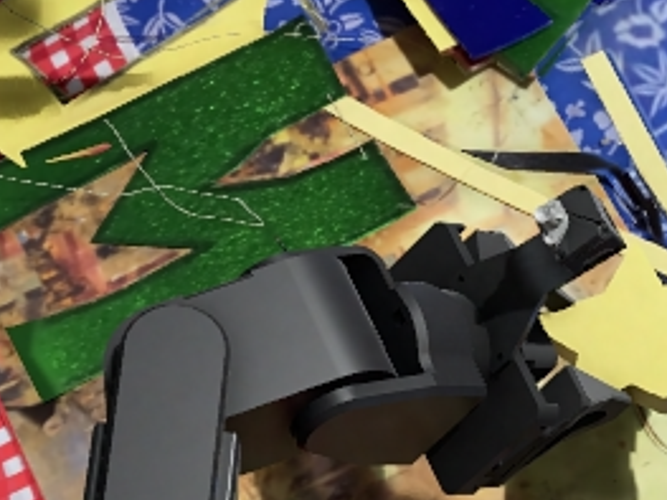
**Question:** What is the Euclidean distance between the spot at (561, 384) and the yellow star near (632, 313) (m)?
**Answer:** Around 0.09 m.

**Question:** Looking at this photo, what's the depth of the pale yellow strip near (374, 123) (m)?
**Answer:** Around 1.34 m.

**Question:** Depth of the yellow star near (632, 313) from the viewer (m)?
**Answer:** Around 1.18 m.

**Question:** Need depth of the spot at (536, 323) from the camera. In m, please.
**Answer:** Around 1.12 m.

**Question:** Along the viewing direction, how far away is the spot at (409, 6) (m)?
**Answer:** Around 1.35 m.

